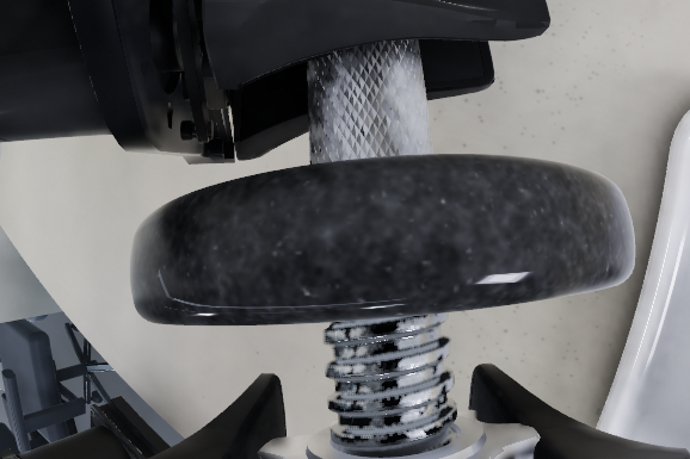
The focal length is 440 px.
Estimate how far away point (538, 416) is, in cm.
8.1
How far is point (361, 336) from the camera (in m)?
0.071
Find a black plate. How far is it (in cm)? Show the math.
Pixel: (189, 270)
Edges: (373, 157), (387, 318)
Apparent size = sqrt((387 - 373)^2 + (318 - 157)^2) = 162 px
Physical size ≈ 1.5 cm
Distance from the camera = focal length * physical size / apparent size = 440 * 1.5 / 162 = 4.1 cm
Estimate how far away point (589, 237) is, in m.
0.046
